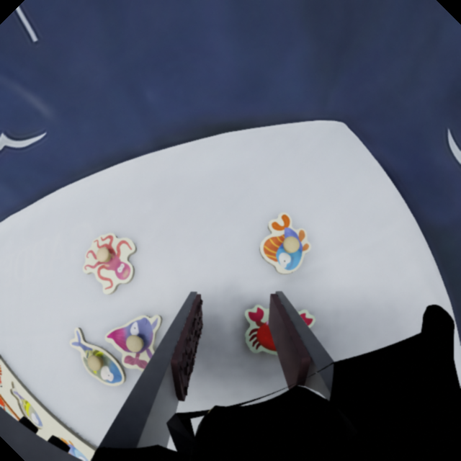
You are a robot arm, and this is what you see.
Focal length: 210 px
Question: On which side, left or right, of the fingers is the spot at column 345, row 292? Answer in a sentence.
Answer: To grasp the spot at column 345, row 292, the jaws have to slide right.

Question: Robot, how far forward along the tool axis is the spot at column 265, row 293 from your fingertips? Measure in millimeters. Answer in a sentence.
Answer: Along the tool axis, the spot at column 265, row 293 sits beyond the tool tip by 52 millimeters.

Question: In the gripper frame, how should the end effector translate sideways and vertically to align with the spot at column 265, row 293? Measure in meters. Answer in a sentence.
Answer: To line the gripper up with the spot at column 265, row 293 in its own frame, it should move 0.024 meters right and 0.012 meters down.

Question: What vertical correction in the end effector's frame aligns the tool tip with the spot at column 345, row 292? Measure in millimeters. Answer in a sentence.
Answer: The up/down offset of the spot at column 345, row 292 from the tool axis, in the gripper's own frame, is 15 millimeters down.

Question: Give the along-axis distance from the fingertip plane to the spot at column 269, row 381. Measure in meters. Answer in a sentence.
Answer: Along where the gripper points, the separation between its tips and the spot at column 269, row 381 is 0.017 meters.

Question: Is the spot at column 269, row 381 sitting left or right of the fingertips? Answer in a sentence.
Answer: Measured against the claw, the spot at column 269, row 381 lies right.

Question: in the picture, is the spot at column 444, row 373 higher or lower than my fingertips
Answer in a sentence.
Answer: The spot at column 444, row 373 is lower in the picture.

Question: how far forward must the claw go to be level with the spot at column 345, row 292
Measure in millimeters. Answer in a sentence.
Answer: Ignoring sideways offset, the spot at column 345, row 292 is ahead of the fingertips along the approach axis by 49 millimeters.

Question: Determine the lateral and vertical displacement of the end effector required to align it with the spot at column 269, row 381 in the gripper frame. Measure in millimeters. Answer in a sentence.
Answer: The in-plane displacement from the gripper axis to the spot at column 269, row 381 amounts to 26 millimeters right and 72 millimeters down.

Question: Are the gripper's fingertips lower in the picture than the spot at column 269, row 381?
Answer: No.

